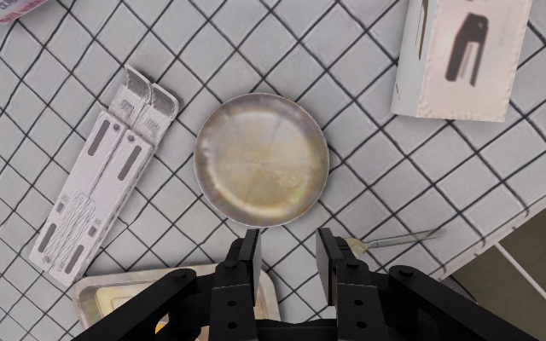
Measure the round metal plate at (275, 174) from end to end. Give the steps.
Actual size ≈ 14.0 cm
Endpoints: (193, 159), (329, 159)
Size in the image = 329 − 193 = 136 px
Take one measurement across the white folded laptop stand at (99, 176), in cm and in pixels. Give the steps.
Actual size ≈ 6.6 cm
Endpoints: (75, 164), (131, 192)
Size in the image = √((131 − 75)² + (192 − 164)²) = 63 px
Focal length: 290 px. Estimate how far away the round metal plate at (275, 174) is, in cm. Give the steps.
Distance from the camera = focal length × actual size / size in the image = 290 × 14.0 / 136 = 29.9 cm
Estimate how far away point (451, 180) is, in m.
0.281
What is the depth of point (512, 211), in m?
0.279
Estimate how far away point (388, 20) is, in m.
0.256
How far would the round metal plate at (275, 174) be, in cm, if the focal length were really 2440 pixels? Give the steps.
Distance from the camera = focal length × actual size / size in the image = 2440 × 14.0 / 136 = 251.2 cm
